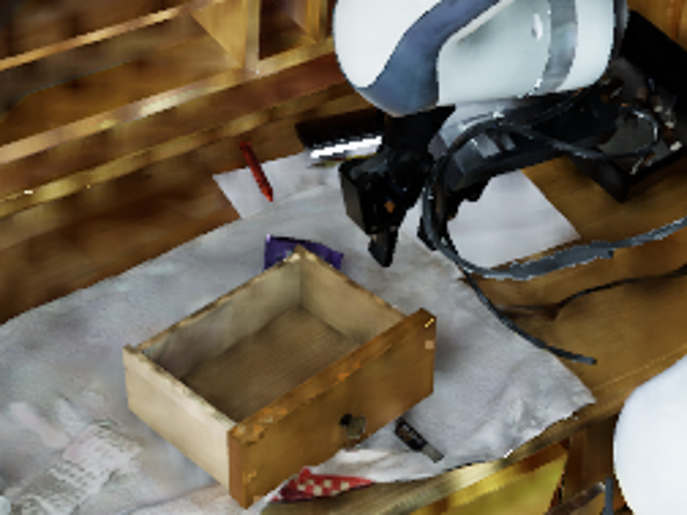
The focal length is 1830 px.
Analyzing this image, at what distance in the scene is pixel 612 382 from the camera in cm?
154.6

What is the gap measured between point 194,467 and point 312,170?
395mm

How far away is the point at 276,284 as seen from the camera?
60.75 inches

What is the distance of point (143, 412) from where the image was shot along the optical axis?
4.838 feet

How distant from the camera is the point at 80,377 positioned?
1514mm

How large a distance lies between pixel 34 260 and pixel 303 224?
0.25 metres

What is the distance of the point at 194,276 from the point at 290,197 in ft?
0.46

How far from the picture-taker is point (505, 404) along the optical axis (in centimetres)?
150.3

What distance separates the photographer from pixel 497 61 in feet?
3.58

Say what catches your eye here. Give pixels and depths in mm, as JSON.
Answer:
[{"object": "wooden drawer", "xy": [328, 358], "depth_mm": 1528}]

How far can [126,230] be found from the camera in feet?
5.46

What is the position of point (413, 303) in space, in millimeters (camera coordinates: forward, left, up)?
(1597, -61, -40)

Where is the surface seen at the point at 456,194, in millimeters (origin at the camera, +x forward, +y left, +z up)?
(1354, -84, 46)

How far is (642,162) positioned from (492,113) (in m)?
0.56

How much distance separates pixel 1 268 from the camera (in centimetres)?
161.7
